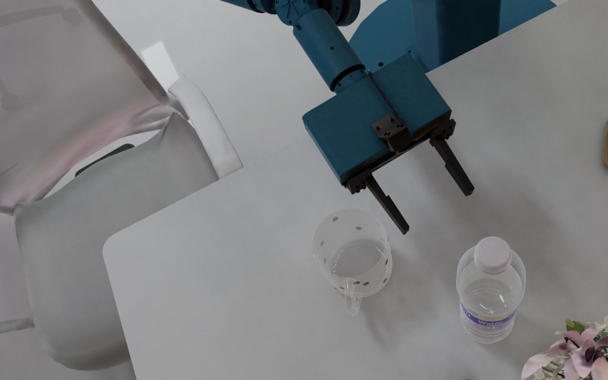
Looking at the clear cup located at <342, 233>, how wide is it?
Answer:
Around 3.4 in.
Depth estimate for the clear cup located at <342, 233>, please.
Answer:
Around 31.3 in.
